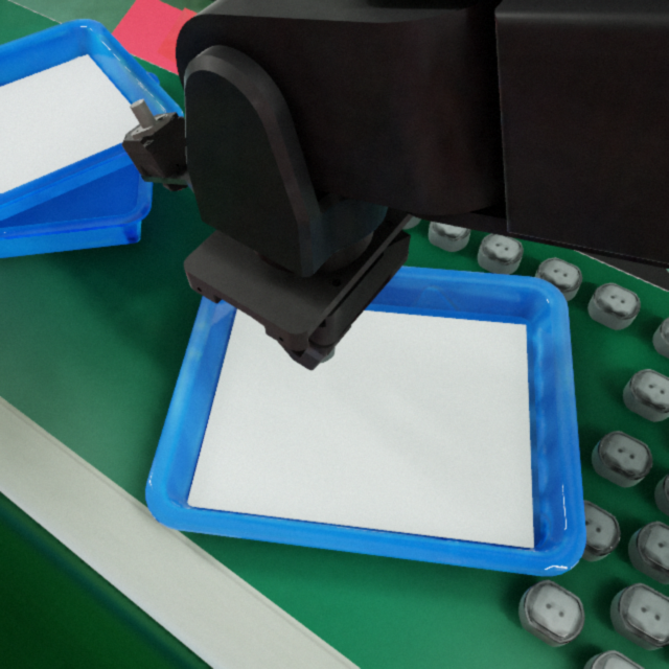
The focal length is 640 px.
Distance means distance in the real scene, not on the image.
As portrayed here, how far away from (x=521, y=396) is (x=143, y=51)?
3.409 feet

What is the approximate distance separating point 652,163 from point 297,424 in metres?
0.258

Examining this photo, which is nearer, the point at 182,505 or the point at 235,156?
the point at 235,156

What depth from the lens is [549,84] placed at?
139 mm

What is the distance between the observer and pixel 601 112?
0.449 ft

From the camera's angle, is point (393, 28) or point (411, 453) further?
point (411, 453)

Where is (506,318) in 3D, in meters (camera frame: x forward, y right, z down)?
(0.401, 0.108, -0.010)

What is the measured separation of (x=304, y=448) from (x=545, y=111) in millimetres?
249

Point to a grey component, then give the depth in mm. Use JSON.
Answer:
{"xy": [630, 614], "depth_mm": 296}

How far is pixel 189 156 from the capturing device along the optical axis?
0.228 meters

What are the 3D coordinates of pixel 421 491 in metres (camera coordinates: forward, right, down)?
(0.341, 0.047, 0.084)

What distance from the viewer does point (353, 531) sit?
12.23 inches

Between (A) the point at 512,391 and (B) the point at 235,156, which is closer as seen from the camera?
(B) the point at 235,156

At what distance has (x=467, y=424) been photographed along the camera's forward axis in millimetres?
361

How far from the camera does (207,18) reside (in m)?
0.185

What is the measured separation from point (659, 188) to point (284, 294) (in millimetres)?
153

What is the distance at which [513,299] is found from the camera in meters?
0.393

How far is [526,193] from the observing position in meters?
0.164

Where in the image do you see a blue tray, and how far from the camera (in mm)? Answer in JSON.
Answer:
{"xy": [559, 421], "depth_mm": 339}
